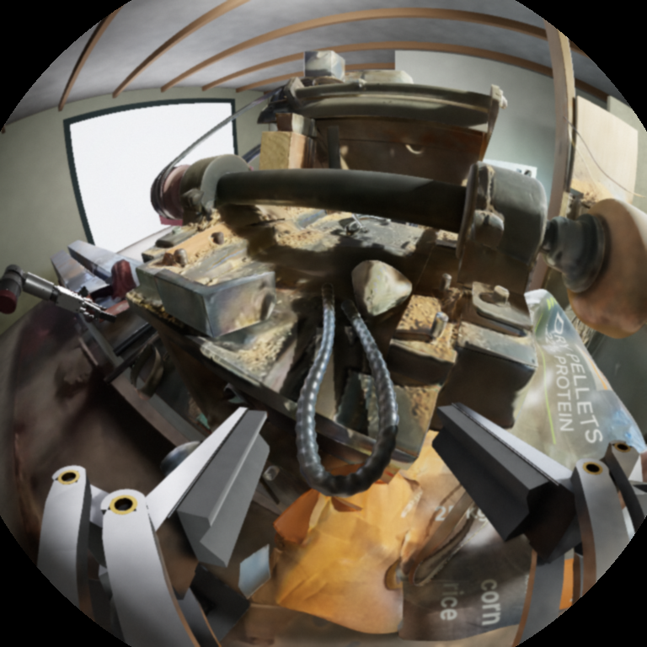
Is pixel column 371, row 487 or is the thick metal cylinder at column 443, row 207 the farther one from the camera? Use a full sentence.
For pixel column 371, row 487 versus the thick metal cylinder at column 443, row 207, the deeper object is pixel column 371, row 487.

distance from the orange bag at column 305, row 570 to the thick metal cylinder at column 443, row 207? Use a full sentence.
Going straight from the orange bag at column 305, row 570 to the thick metal cylinder at column 443, row 207 covers 42.3 cm.

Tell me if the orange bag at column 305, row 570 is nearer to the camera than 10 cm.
No.

